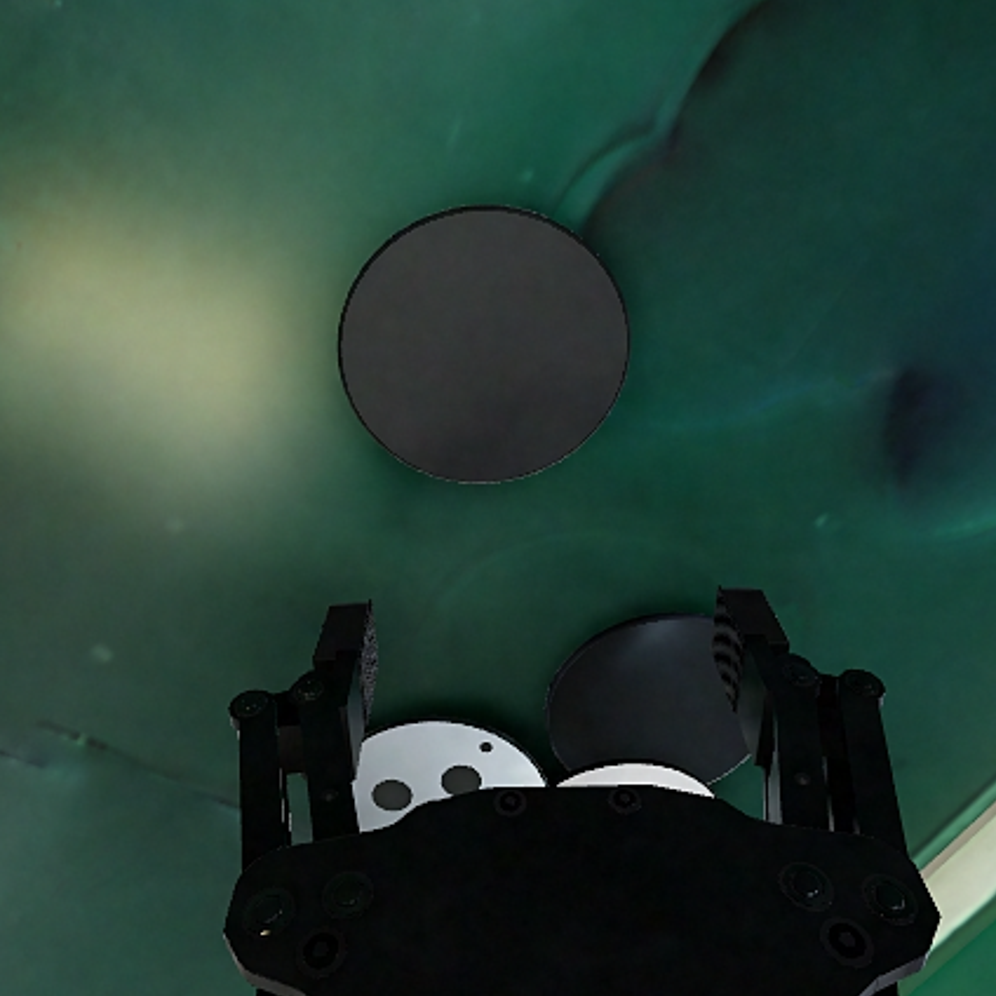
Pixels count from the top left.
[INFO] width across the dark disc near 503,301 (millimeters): 63
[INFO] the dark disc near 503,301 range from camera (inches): 7
